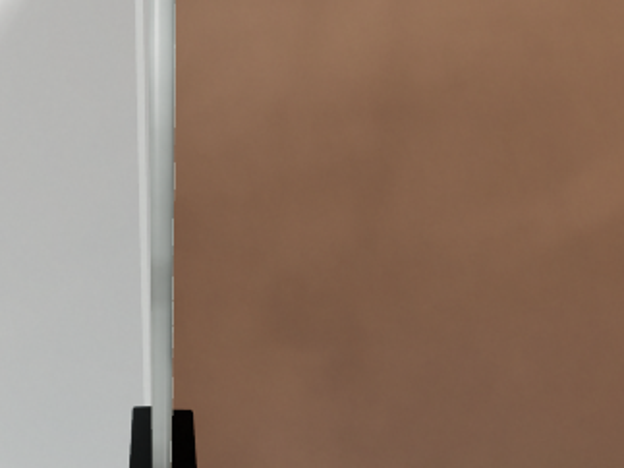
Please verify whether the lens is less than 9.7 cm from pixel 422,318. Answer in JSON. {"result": false}
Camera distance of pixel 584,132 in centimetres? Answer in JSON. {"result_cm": 22.2}
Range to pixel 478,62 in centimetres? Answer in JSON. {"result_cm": 21.2}
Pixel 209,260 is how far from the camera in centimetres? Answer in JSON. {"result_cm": 22.5}
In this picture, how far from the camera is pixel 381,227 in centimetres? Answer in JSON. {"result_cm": 22.6}
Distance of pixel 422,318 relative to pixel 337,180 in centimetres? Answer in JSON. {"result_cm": 5.6}
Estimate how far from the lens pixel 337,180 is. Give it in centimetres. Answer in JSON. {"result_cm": 22.0}
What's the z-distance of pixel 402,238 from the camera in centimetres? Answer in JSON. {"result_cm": 22.9}
